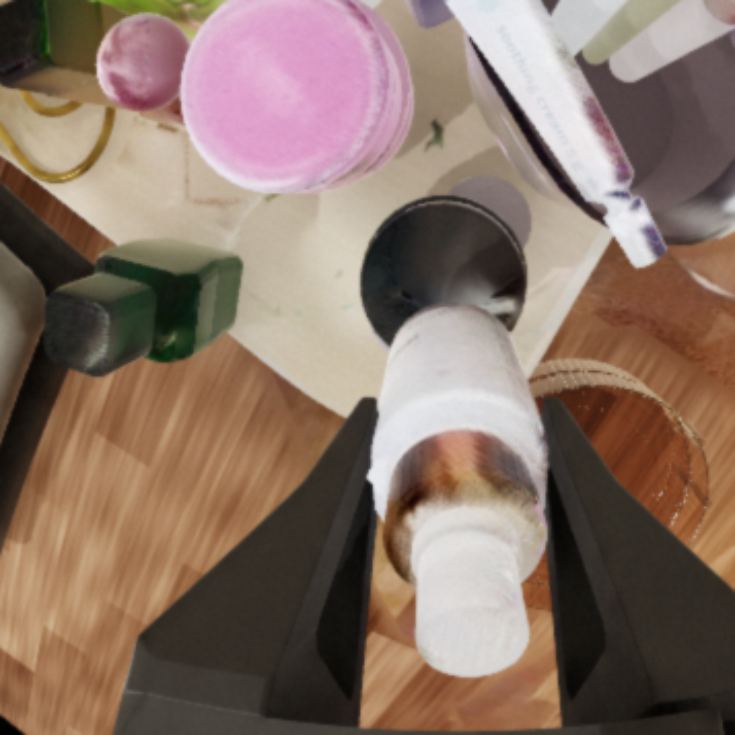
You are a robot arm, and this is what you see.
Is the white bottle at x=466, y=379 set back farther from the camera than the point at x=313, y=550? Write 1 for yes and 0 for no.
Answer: 1
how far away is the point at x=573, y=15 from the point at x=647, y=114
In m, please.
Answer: Around 0.094m, point to point.
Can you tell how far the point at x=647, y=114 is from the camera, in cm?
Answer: I'd say 23.9cm.
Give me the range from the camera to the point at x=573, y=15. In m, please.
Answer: Estimated at 0.167m.
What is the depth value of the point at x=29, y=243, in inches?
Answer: That's 20.0in.
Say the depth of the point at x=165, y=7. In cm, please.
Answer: Maybe 20.5cm.
